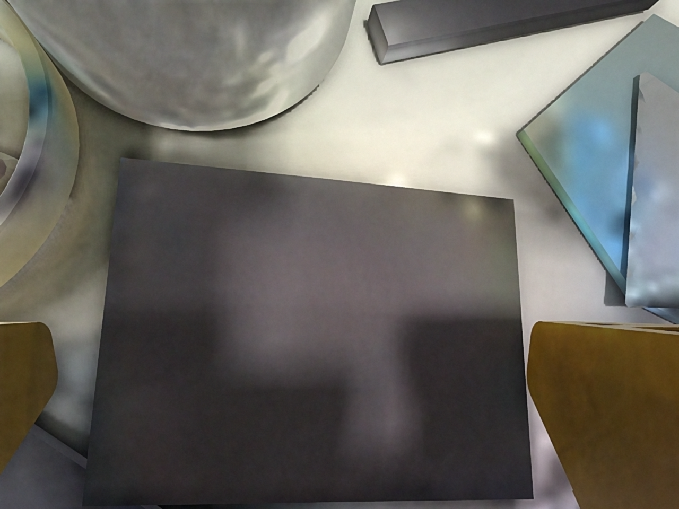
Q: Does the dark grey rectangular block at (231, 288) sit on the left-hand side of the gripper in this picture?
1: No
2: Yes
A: 2: Yes
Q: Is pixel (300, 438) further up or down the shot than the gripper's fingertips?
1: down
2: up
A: 1: down
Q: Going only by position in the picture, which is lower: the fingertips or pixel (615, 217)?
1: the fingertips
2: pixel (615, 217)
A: 1: the fingertips
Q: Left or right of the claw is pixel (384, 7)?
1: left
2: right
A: 2: right
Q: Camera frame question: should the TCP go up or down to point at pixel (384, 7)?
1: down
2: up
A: 2: up
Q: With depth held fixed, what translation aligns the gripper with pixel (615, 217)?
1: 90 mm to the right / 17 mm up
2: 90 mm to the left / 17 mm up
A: 1: 90 mm to the right / 17 mm up
